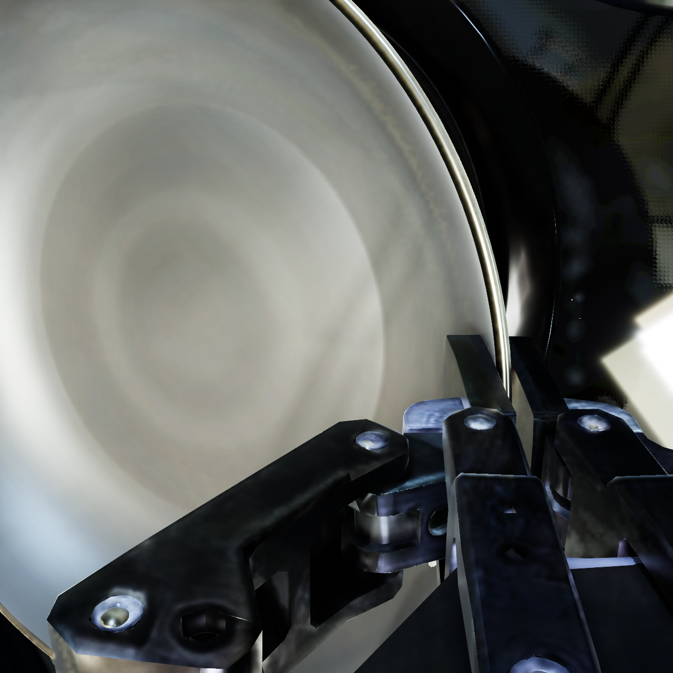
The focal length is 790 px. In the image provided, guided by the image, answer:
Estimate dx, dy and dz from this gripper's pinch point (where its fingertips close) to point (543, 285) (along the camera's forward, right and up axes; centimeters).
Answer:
(6.0, 2.9, 2.4)

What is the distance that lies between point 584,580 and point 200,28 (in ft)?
0.539

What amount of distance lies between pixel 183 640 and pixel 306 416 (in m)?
0.139

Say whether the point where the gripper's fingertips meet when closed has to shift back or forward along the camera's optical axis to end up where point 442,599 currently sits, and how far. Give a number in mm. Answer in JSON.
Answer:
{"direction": "back", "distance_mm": 78}

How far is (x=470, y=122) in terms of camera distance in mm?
235

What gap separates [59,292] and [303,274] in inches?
3.70

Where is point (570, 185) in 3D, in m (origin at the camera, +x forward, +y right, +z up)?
(0.228, 0.068, 0.044)

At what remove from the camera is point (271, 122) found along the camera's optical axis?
205 millimetres

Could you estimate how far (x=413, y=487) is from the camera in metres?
0.120

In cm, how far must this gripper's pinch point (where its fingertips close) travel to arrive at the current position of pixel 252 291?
7.6

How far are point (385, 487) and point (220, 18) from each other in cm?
13.2

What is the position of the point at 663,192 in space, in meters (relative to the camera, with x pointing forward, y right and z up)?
(0.215, 0.090, 0.039)

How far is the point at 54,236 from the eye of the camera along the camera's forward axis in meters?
0.252

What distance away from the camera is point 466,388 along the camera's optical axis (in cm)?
14.4

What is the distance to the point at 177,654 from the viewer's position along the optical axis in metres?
0.081

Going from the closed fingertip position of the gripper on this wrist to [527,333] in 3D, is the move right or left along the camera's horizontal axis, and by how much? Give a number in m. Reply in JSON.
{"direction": "right", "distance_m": 0.026}

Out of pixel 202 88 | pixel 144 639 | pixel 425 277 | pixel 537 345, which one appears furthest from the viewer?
pixel 537 345

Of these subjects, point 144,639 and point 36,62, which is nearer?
point 144,639

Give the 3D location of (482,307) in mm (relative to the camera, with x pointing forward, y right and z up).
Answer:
(161, 30, 6)

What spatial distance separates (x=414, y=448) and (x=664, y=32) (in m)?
0.147

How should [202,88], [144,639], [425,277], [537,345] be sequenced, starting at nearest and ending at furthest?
1. [144,639]
2. [425,277]
3. [202,88]
4. [537,345]

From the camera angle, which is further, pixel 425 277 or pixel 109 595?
pixel 425 277

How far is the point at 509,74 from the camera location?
0.230 meters

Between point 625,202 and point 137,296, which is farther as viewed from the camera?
point 137,296

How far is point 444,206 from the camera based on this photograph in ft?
0.554

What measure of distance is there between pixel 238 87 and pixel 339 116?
1.31 inches

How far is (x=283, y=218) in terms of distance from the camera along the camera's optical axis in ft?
0.690
